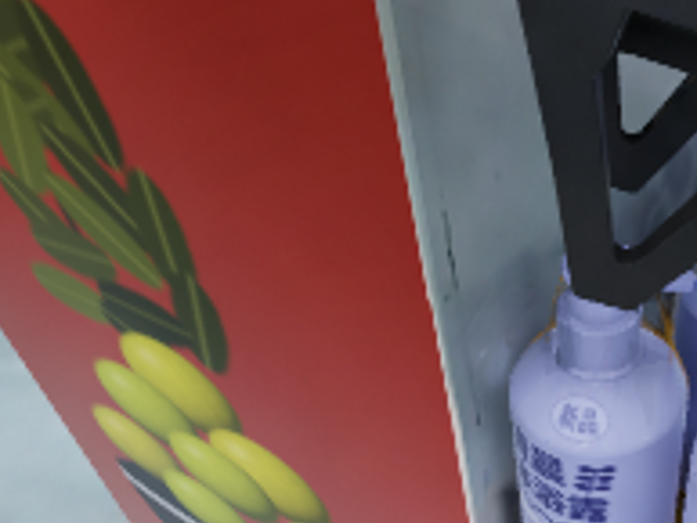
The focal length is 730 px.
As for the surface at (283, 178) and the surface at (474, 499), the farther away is the surface at (474, 499).
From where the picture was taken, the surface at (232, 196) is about 33 centimetres away.
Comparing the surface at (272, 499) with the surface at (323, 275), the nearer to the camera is the surface at (323, 275).
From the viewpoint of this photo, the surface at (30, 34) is 36 centimetres away.
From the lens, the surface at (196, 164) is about 33 centimetres away.
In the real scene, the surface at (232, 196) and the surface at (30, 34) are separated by 11 centimetres, point to point.
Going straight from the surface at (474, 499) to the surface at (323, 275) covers 13 centimetres.
